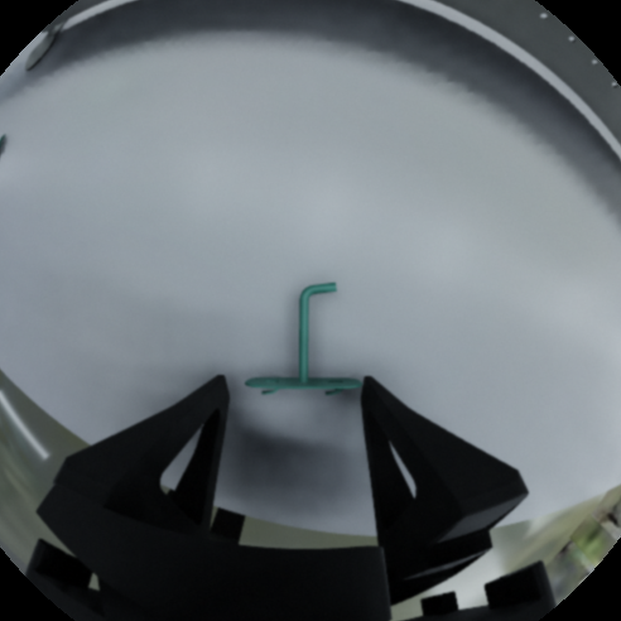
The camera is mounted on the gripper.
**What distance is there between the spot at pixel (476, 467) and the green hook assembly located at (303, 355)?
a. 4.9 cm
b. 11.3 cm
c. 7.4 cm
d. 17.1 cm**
c.

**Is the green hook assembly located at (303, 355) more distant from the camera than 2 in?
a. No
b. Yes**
b.

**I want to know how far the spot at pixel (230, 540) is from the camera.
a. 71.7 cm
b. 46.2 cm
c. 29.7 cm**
c.

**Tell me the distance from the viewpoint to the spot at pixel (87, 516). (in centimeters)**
2.7 cm

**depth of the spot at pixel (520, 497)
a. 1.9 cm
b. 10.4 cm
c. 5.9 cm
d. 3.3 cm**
d.

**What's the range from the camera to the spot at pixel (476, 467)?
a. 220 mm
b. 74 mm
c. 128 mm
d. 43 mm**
d.

